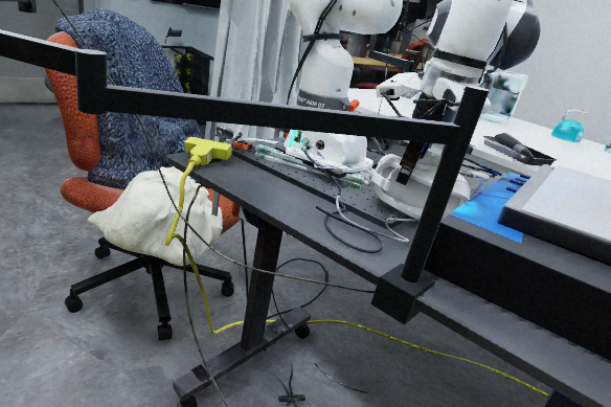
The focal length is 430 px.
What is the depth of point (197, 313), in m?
1.68
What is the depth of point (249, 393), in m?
1.38
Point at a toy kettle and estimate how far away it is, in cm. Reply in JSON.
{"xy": [576, 129], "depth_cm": 181.6}
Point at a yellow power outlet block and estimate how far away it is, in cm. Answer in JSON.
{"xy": [219, 151], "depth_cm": 98.8}
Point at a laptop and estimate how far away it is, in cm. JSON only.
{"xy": [603, 207], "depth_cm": 72.2}
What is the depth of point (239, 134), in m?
1.08
